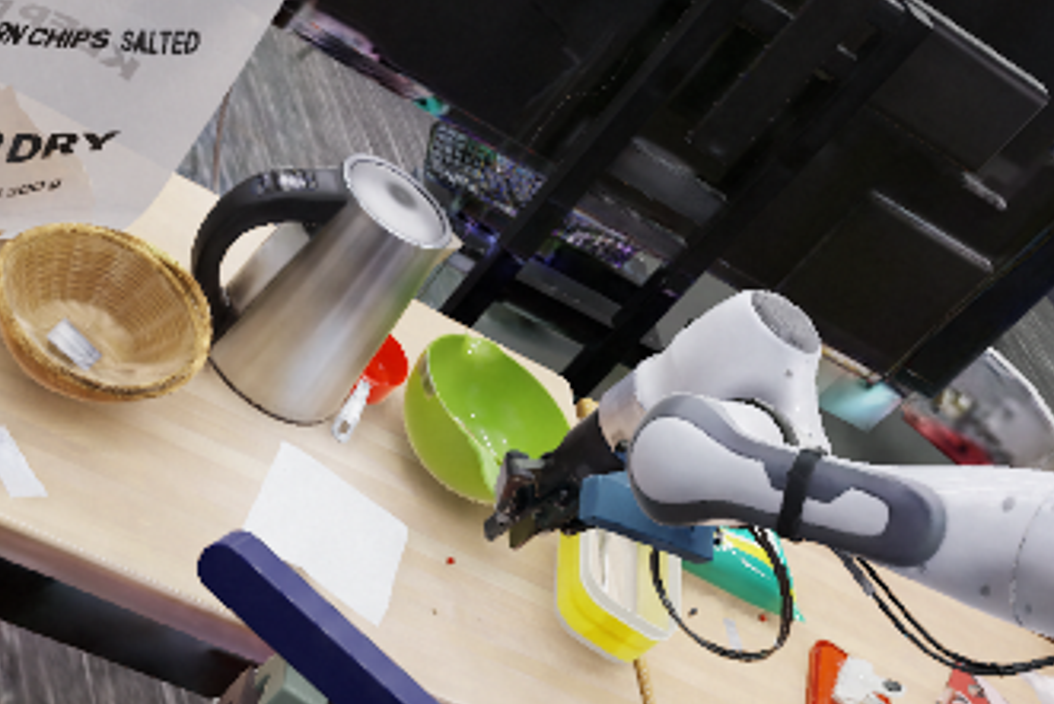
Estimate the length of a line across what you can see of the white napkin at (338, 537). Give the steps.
Actual size ≈ 14.5 cm
Edges: (264, 484), (394, 578)
Size in the image = √((394 - 264)² + (578 - 484)²) = 160 px
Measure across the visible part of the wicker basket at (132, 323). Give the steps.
Actual size ≈ 17.7 cm
Edges: (5, 258), (196, 354)
Size in the image = √((196 - 5)² + (354 - 258)²) = 214 px
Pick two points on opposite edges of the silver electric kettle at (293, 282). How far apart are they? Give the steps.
Actual size ≈ 24.6 cm
Edges: (221, 379), (384, 162)
Size in the image = √((384 - 221)² + (379 - 162)²) = 271 px
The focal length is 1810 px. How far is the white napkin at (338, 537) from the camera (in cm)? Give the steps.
Distance = focal length × actual size / size in the image = 1810 × 14.5 / 160 = 164.0 cm
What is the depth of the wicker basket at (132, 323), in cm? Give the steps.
Distance = focal length × actual size / size in the image = 1810 × 17.7 / 214 = 149.7 cm
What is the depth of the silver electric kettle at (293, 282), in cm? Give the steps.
Distance = focal length × actual size / size in the image = 1810 × 24.6 / 271 = 164.3 cm
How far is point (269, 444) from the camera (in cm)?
165.7
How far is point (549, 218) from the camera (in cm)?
277.3
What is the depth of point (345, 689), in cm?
95.6
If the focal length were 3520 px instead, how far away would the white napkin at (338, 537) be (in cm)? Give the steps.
Distance = focal length × actual size / size in the image = 3520 × 14.5 / 160 = 319.0 cm
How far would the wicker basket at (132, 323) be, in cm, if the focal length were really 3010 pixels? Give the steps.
Distance = focal length × actual size / size in the image = 3010 × 17.7 / 214 = 249.0 cm
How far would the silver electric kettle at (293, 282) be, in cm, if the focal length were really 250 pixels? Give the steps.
Distance = focal length × actual size / size in the image = 250 × 24.6 / 271 = 22.7 cm
